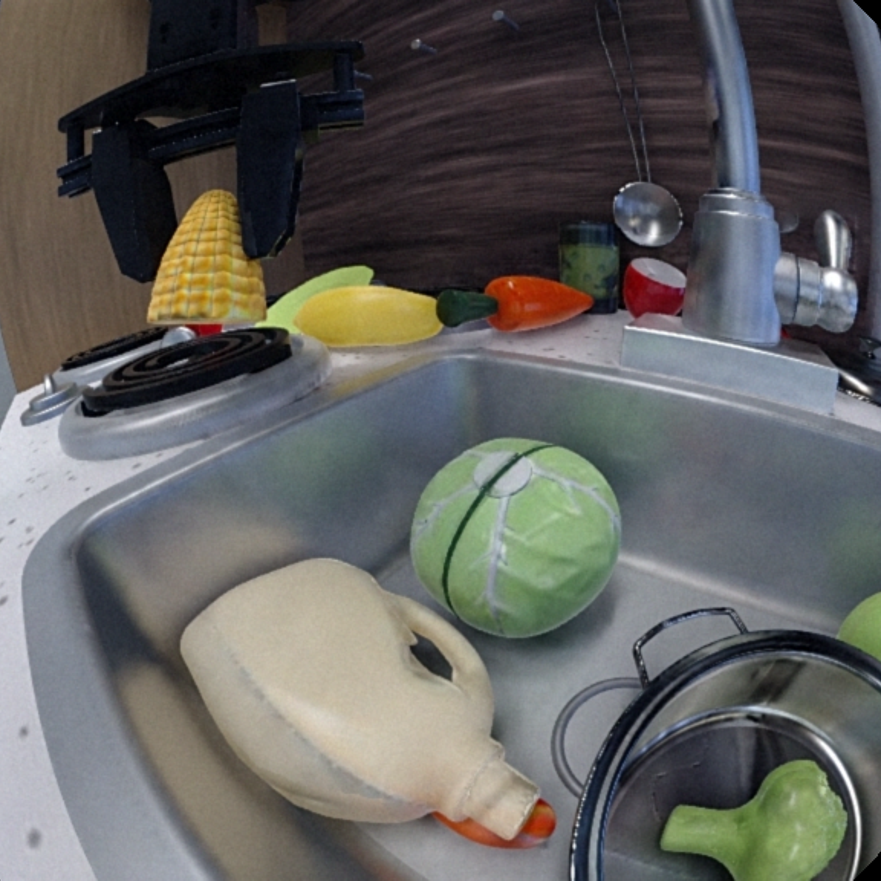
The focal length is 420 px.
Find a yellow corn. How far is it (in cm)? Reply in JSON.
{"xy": [210, 254], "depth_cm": 9.3}
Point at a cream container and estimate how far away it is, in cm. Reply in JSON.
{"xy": [325, 692], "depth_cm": 7.4}
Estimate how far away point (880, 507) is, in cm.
8.1
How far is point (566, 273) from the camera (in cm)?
27.0
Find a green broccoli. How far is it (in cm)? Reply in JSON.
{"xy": [679, 826], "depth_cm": 5.1}
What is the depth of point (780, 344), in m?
0.129
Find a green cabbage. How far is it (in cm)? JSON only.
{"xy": [526, 543], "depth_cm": 9.5}
